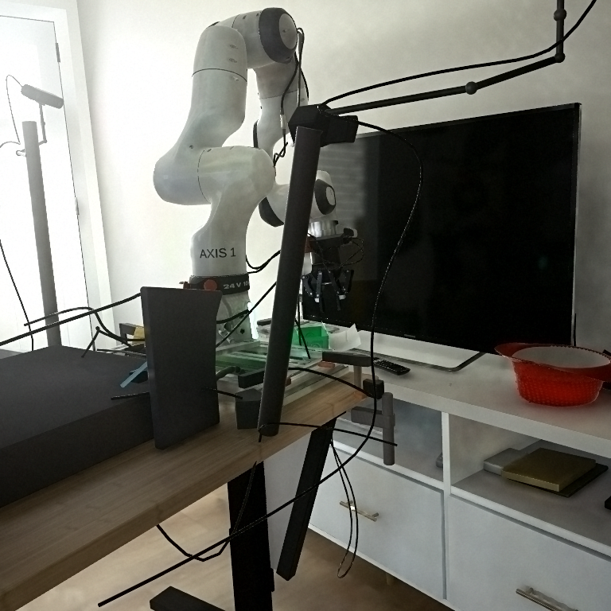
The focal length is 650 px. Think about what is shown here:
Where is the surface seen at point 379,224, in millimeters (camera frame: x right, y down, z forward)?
(213, -231, 1868)

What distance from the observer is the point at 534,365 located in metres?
1.30

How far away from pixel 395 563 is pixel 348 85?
1482mm

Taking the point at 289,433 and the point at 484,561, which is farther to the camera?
the point at 484,561

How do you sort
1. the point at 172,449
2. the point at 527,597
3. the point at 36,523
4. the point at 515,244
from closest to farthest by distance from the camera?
the point at 36,523 → the point at 172,449 → the point at 527,597 → the point at 515,244

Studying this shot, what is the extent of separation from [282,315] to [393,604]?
114.0cm

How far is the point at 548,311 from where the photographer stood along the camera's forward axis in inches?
58.70

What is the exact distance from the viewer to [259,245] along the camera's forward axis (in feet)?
8.82

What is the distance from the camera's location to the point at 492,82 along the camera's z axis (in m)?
0.72

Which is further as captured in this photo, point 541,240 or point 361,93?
point 361,93

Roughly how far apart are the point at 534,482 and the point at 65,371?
0.99 meters

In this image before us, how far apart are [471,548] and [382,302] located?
73.1 cm

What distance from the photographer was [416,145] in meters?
1.73

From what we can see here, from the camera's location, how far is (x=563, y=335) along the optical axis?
146.9 centimetres

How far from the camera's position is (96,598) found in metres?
1.80

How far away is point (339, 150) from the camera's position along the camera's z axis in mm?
1963

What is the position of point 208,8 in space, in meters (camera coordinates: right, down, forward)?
(-0.403, -1.227, 2.695)
